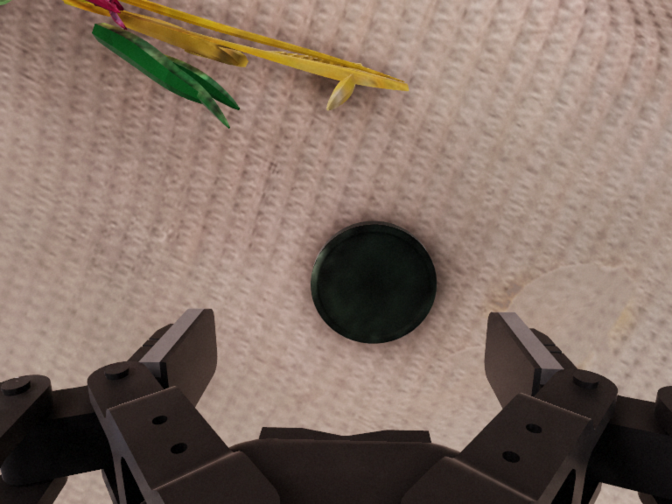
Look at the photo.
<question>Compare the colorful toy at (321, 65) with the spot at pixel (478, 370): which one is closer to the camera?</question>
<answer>the colorful toy at (321, 65)</answer>
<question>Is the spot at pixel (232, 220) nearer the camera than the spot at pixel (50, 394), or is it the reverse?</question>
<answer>the spot at pixel (50, 394)</answer>
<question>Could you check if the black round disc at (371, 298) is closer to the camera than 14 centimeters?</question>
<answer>no</answer>
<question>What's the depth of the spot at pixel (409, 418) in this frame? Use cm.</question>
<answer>24.2 centimeters</answer>
